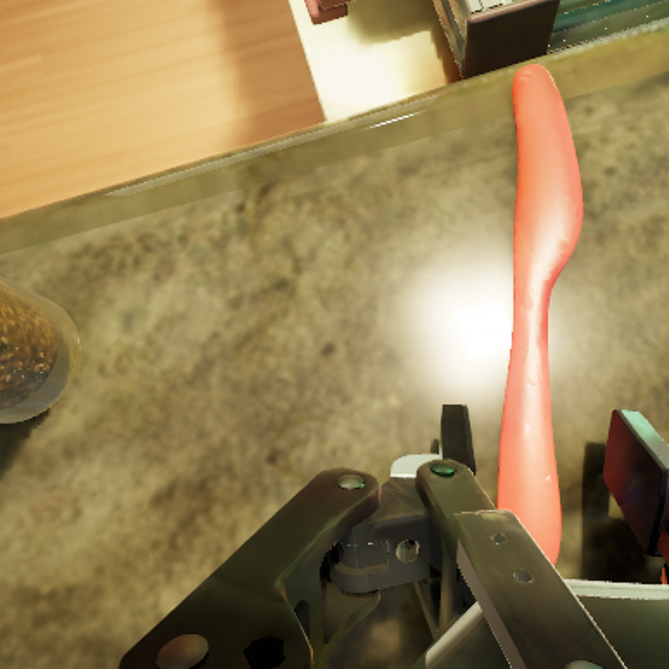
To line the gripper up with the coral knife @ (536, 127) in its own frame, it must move 3.5 inches up.
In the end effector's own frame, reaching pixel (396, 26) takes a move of 1.8 inches to the left, 5.4 inches up and 5.9 inches forward.
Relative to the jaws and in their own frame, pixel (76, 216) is 6.0 inches to the left, 2.3 inches up and 2.1 inches forward.
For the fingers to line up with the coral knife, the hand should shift 0.3 inches to the right.
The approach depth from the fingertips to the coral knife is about 2.5 inches.
